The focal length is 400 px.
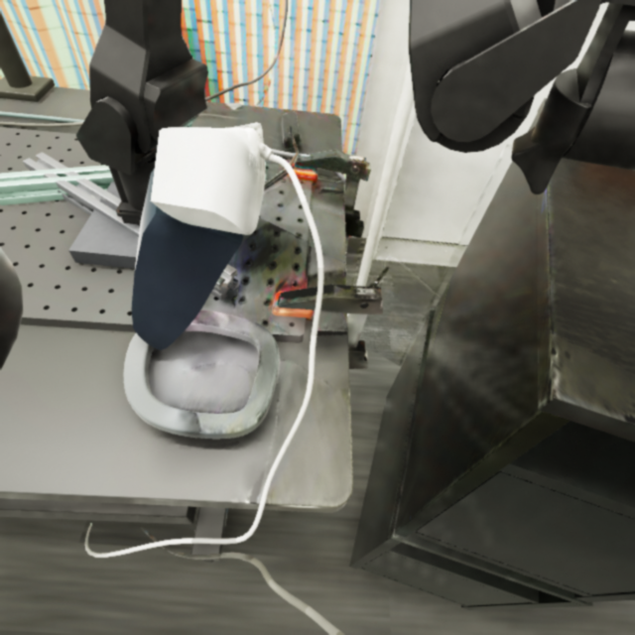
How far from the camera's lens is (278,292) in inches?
15.59

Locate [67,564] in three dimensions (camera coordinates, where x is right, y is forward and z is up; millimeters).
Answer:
(-619, 984, -611)

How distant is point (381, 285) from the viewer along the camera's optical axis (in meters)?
1.643

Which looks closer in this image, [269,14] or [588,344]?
[588,344]

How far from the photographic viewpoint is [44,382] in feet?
1.115

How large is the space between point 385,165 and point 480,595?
0.999 metres

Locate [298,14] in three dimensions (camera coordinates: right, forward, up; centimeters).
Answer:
(-4.9, 101.2, 77.2)

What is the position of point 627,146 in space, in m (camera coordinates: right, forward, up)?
(0.145, 0.186, 0.080)

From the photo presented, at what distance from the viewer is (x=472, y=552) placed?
59.3 centimetres

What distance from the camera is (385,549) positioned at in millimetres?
729

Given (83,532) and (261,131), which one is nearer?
(261,131)

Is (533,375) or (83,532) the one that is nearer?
(533,375)

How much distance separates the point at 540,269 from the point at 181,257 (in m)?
0.316

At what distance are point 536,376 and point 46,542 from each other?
122.5 cm

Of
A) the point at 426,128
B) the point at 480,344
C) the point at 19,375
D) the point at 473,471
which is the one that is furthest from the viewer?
the point at 480,344

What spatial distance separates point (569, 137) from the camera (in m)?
0.192

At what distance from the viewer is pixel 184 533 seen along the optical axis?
1046 mm

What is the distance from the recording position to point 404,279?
167.4 cm

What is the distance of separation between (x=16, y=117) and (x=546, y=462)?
795mm

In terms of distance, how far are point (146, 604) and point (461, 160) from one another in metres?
1.681

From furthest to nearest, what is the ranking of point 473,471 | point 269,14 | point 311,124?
point 269,14 > point 311,124 > point 473,471

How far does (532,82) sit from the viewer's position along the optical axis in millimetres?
176

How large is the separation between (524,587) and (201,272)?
80.4cm
